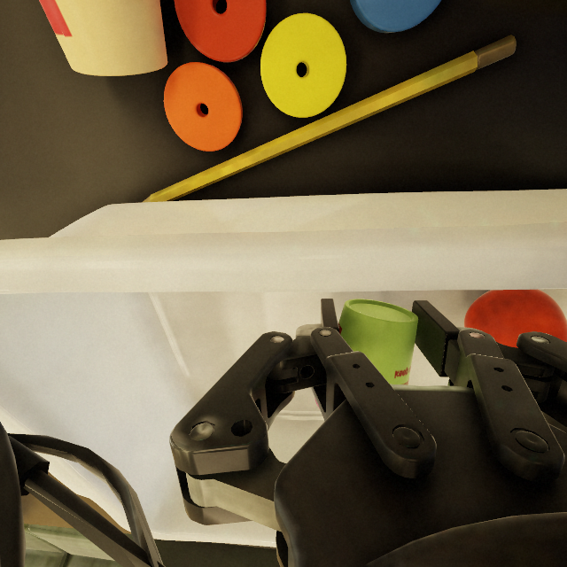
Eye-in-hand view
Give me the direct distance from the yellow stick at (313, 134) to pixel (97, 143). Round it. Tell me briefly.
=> The straight-line distance between the yellow stick at (313, 134) and pixel (97, 143) is 11 cm.
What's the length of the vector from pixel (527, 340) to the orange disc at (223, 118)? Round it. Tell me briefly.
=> Going straight from pixel (527, 340) to the orange disc at (223, 118) covers 15 cm.
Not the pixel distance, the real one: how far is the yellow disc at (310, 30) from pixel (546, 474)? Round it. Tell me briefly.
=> Pixel (546, 474) lies at a distance from the yellow disc at (310, 30) of about 15 cm.
